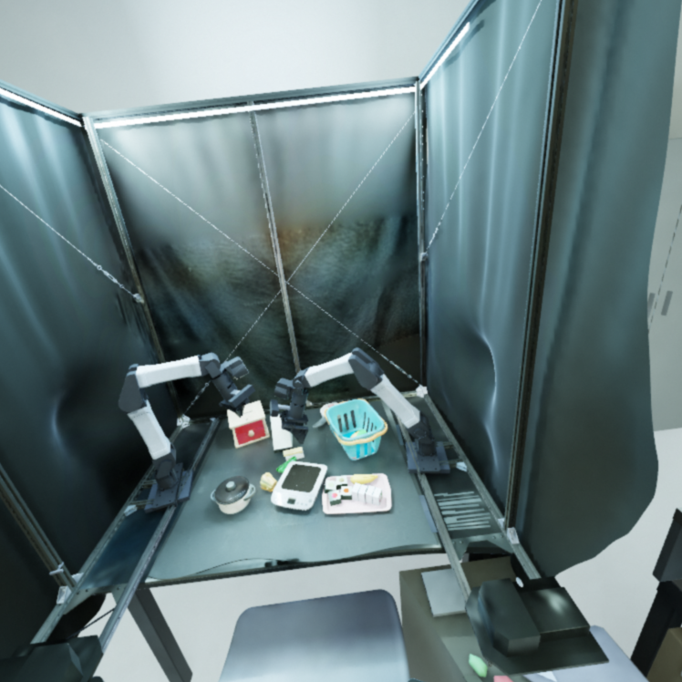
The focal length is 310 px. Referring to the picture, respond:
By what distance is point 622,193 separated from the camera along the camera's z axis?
462 millimetres

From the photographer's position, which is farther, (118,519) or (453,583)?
(118,519)

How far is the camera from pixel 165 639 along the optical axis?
43.50 inches

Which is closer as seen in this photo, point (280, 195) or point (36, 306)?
point (36, 306)

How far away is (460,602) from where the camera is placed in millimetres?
887

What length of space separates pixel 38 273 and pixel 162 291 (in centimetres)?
44.5

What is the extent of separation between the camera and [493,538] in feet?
2.820

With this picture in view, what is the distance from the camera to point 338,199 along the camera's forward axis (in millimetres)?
1229

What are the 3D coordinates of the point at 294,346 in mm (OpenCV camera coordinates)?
(-211, 23, 1413)

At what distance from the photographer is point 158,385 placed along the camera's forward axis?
137.2cm

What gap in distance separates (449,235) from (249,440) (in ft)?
3.704

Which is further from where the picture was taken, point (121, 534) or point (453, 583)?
point (121, 534)

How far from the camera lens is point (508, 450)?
84.2 cm

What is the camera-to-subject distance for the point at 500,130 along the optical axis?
28.15 inches

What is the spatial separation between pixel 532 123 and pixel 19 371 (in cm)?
128.7

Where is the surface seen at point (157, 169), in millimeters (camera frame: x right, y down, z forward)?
(-686, -640, 1152)

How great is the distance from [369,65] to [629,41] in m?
1.676
